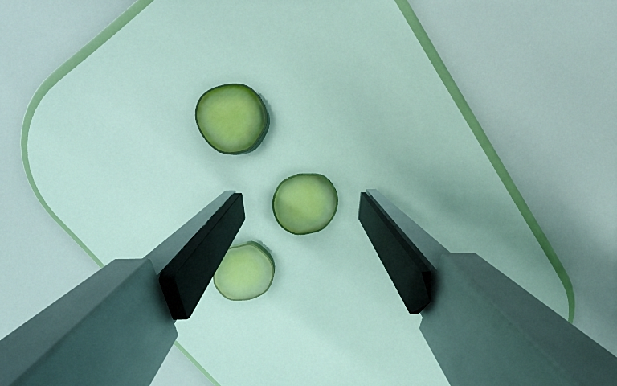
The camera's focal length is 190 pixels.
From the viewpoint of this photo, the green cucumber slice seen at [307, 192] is 9.6 centimetres away.
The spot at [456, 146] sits 10.0 centimetres from the camera.
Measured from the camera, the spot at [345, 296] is 10.8 centimetres away.
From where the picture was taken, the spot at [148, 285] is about 3.5 centimetres away.
